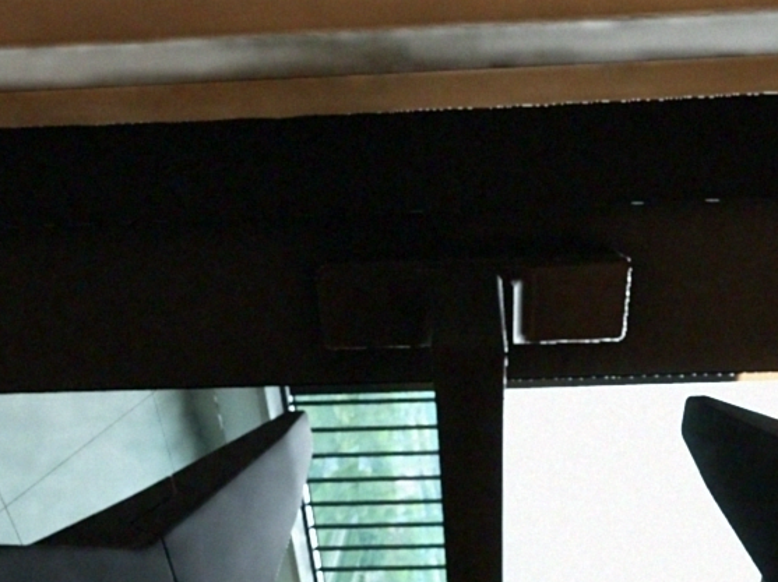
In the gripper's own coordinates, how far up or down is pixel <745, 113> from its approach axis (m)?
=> 0.069 meters up
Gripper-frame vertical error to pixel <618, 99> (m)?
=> 0.073 meters up
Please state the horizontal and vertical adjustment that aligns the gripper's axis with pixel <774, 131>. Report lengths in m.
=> 0.098 meters right / 0.064 meters up
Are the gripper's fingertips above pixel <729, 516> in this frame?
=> yes
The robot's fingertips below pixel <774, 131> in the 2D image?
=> yes
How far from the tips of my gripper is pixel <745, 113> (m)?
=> 0.135 meters
